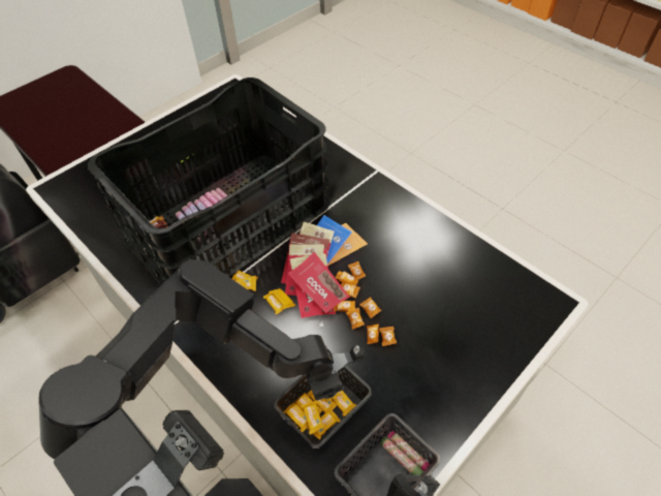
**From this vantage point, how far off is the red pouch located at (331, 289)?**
4.9 feet.

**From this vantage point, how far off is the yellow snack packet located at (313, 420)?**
4.2 feet.

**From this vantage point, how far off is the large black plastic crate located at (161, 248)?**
4.4 feet.

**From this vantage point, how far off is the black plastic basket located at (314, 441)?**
4.2 feet.

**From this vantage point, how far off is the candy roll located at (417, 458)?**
4.0 feet.

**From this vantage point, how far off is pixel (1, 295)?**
7.6 feet.

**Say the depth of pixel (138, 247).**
5.0 feet.

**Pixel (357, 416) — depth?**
4.3 feet.

